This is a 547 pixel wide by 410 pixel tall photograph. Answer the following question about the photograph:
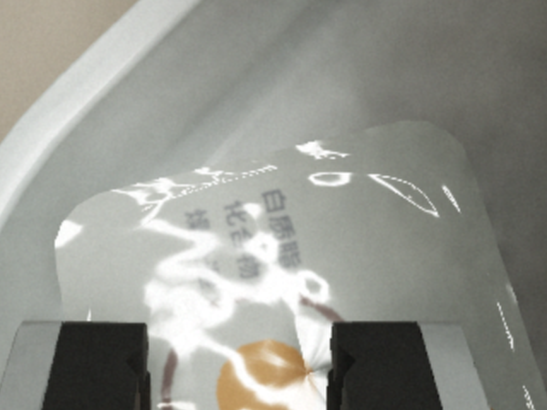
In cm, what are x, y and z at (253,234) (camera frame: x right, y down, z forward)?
(-0.3, 0.4, 12.8)

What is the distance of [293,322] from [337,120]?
0.256ft

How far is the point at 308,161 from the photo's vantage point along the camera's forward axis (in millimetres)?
131

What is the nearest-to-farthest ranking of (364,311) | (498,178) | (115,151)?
(364,311), (115,151), (498,178)

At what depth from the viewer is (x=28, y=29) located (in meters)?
0.202

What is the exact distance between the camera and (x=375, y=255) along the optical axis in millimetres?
129

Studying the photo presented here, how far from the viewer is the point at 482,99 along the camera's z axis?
197mm

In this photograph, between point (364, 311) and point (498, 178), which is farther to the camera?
point (498, 178)

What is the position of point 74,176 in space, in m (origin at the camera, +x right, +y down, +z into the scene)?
(-0.036, -0.005, 0.154)

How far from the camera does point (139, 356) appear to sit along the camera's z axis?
9.8 centimetres

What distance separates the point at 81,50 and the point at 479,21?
0.310ft

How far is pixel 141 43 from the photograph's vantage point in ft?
0.470

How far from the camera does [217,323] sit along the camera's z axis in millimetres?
126

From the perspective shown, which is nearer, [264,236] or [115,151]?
[264,236]

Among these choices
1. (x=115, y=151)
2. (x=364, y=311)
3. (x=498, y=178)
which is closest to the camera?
(x=364, y=311)

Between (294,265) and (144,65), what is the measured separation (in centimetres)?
4.5

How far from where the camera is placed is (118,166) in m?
0.169

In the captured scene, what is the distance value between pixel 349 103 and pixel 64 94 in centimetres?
7.6

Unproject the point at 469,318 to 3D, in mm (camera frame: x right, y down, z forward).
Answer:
(28, 16, 127)

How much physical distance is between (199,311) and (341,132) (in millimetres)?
80

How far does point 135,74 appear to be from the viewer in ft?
0.479

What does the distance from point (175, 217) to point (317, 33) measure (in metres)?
0.084
